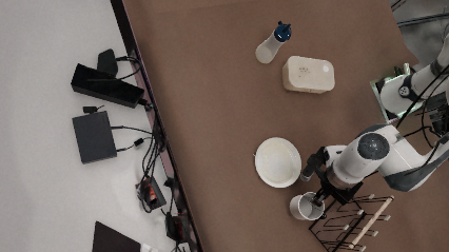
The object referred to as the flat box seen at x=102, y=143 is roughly 6in long.
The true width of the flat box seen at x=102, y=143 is 4in.
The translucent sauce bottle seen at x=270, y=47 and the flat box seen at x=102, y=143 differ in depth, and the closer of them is the flat box.
